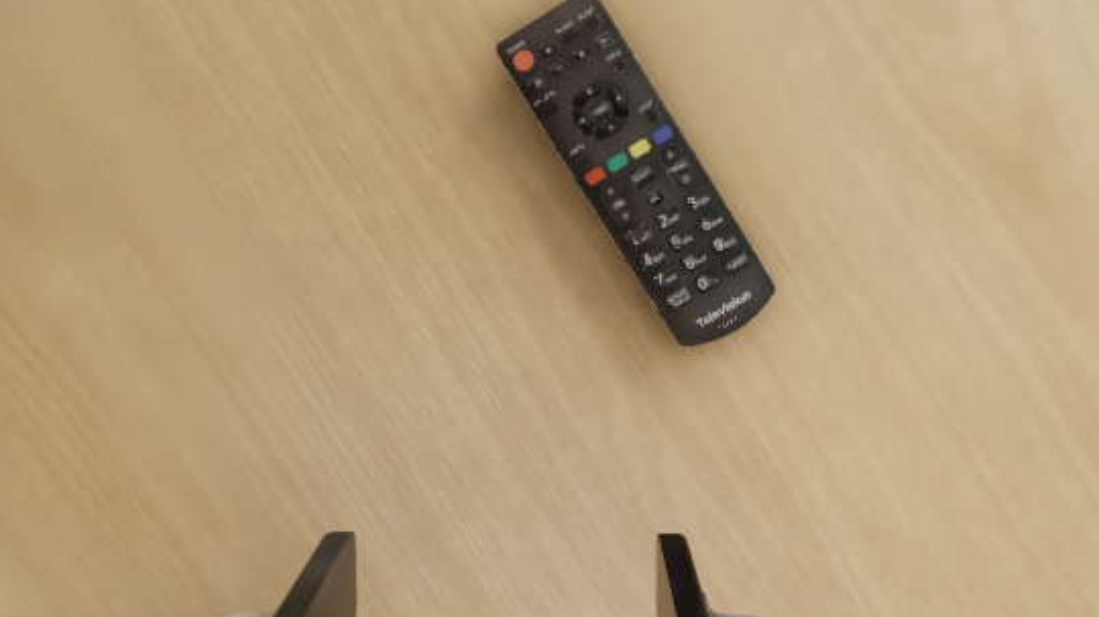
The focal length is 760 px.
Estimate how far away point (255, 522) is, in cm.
36.1
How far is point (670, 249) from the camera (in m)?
0.330
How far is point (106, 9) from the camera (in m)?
0.343
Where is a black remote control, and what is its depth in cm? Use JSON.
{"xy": [676, 255], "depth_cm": 33.1}
